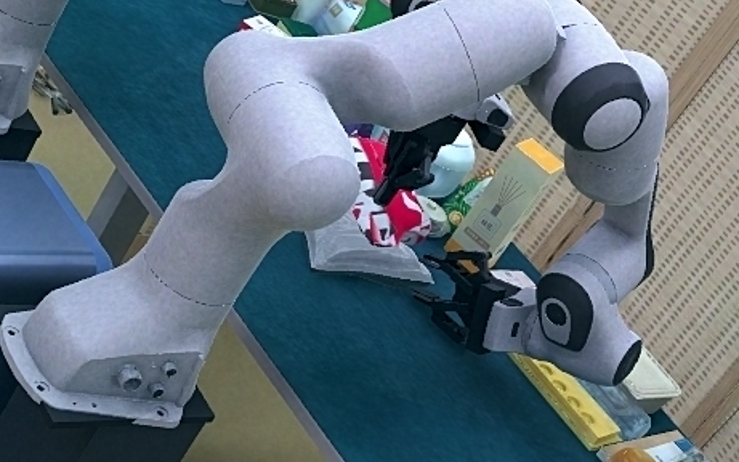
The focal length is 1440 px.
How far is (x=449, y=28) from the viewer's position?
55.83 inches

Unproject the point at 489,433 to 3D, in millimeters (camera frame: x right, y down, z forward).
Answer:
(156, 264, 1869)

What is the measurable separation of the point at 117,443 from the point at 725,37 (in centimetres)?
156.1

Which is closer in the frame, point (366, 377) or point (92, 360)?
point (92, 360)

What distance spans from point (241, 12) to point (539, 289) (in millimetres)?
969

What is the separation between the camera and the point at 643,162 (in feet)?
5.306

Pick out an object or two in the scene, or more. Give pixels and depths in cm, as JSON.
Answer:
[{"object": "long yellow box", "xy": [573, 397], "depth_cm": 201.7}]

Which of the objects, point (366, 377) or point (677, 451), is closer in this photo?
point (366, 377)

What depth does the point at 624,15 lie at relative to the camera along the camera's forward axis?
2769mm

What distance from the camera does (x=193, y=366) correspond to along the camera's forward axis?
1.528m

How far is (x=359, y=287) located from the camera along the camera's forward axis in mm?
1994

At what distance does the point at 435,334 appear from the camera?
200.2 centimetres

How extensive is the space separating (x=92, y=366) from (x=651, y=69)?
67.6 centimetres

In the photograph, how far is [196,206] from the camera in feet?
4.737

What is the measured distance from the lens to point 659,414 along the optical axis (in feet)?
7.115

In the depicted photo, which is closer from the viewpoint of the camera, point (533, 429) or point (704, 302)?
point (533, 429)

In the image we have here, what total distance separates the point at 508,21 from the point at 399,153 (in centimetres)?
48.9

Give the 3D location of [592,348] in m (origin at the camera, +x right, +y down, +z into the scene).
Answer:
(0.283, 0.150, 1.823)
